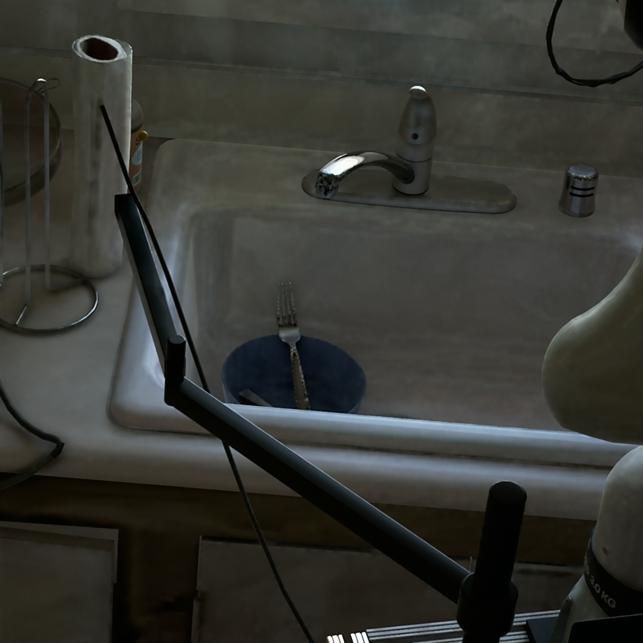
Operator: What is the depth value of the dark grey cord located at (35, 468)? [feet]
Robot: 6.8 ft.
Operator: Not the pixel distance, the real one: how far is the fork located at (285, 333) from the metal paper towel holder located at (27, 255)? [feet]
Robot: 1.2 ft.
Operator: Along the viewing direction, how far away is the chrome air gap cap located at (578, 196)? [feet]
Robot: 8.1 ft.
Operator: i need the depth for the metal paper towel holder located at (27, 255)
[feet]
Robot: 7.3 ft.
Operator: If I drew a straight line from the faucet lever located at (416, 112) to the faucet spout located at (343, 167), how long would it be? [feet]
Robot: 0.6 ft.
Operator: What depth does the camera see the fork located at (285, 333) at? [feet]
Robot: 8.0 ft.
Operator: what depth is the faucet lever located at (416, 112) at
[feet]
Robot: 7.9 ft.
